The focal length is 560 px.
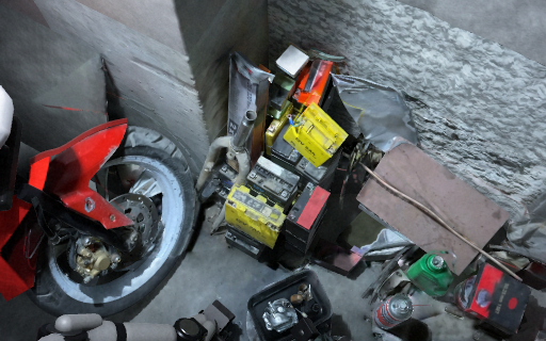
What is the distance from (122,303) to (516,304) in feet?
3.257

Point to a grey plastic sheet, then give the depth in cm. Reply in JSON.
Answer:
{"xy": [364, 103], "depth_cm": 131.3}

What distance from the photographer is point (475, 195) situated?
1.416m

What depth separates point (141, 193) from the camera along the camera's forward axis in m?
1.407

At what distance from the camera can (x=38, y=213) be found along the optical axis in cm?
111.3

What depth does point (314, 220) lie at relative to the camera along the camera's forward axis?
1.298m

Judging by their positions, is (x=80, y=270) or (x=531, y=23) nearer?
(x=531, y=23)

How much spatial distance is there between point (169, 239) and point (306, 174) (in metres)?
0.444

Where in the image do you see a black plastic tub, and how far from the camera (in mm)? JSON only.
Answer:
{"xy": [285, 289], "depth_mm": 1283}

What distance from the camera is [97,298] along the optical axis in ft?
4.517

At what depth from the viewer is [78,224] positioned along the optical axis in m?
1.200

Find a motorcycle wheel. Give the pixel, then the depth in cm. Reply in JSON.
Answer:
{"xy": [171, 171], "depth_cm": 142.1}

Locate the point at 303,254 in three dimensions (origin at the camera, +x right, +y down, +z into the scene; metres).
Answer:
(0.083, 0.229, 1.525)

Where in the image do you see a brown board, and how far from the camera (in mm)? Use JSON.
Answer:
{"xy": [484, 212], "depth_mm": 1411}

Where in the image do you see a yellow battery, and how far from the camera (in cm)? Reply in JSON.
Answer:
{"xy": [316, 135], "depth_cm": 124.8}

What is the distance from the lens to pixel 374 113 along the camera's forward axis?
137.6cm

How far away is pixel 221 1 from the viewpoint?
1.035m

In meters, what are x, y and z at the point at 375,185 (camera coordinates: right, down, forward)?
(0.272, 0.041, 1.477)

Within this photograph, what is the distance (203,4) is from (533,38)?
57.4cm

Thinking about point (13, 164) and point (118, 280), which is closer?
point (13, 164)

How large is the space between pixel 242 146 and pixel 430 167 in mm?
501

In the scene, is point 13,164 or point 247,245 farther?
point 247,245
